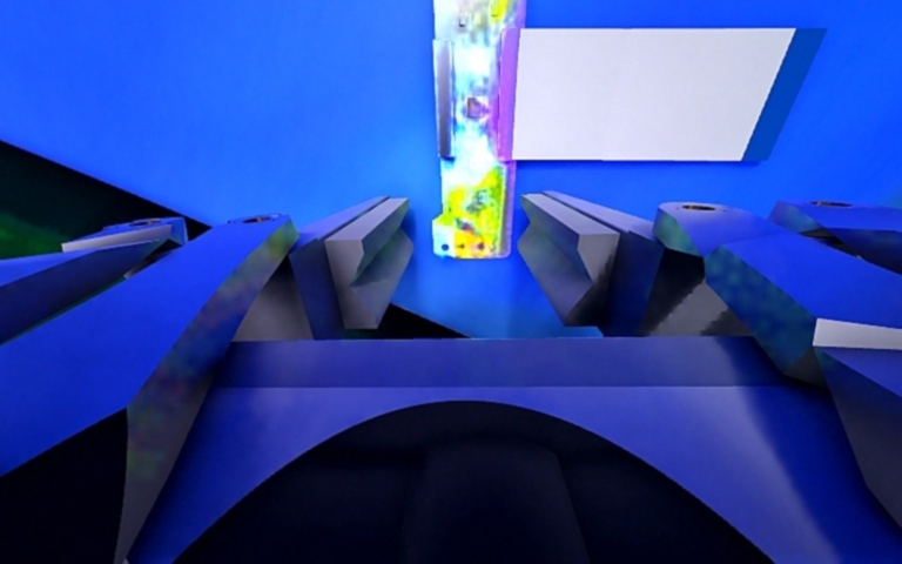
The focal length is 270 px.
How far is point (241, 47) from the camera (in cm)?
9.4
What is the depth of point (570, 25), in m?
0.089
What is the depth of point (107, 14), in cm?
9.1
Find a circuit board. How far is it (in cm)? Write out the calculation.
Location: (491, 67)
Opposite edges: (436, 129), (781, 129)
Span in pixels = 781 − 436 = 345 px
Real span ≈ 12.1 cm
Distance = focal length × real span / span in pixels = 270 × 12.1 / 345 = 9.5 cm
